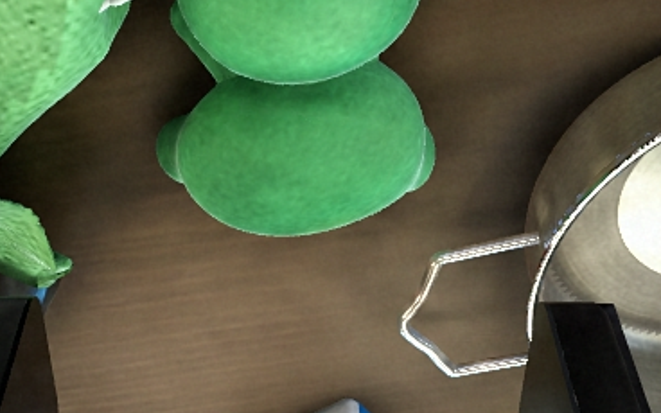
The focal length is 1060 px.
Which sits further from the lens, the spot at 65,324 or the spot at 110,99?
the spot at 65,324
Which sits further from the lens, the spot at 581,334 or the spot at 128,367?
the spot at 128,367
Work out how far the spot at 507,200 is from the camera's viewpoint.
around 22.8 cm
